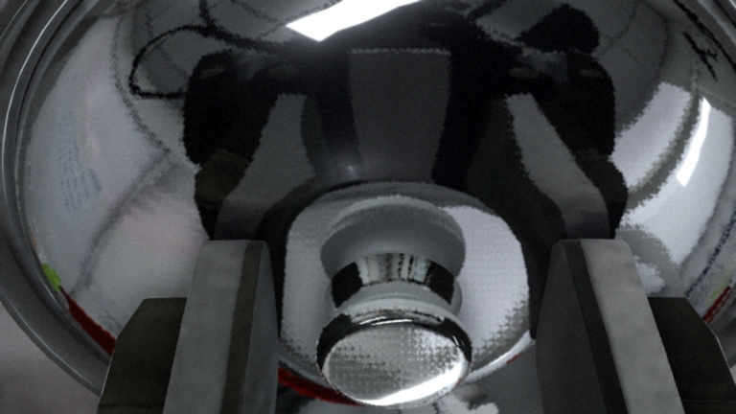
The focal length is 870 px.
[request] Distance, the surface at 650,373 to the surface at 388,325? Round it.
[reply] 1 inch
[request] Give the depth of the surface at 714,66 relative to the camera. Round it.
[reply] 3 inches
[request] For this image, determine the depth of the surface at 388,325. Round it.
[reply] 3 inches
